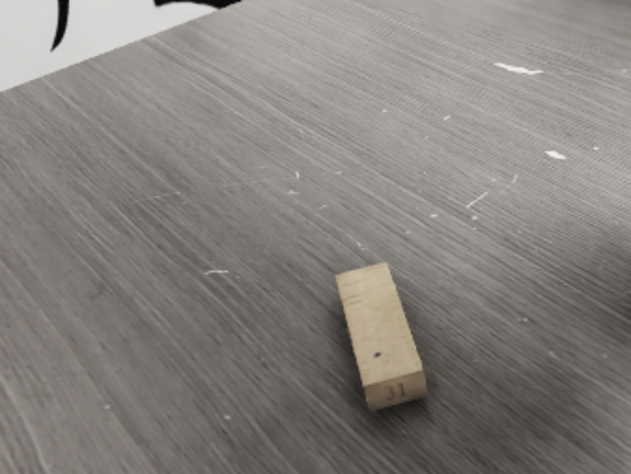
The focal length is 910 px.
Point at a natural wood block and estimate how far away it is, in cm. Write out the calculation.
Pixel: (372, 346)
Edge pixels: (353, 343), (408, 328)
Span in the image = sqrt((408 - 353)**2 + (343 - 328)**2) = 57 px
Physical span ~ 2.4 cm
Depth = focal length * physical span / span in the image = 910 * 2.4 / 57 = 38.3 cm
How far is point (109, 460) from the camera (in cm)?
35.8
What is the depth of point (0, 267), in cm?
48.0
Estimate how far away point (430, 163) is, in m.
0.508
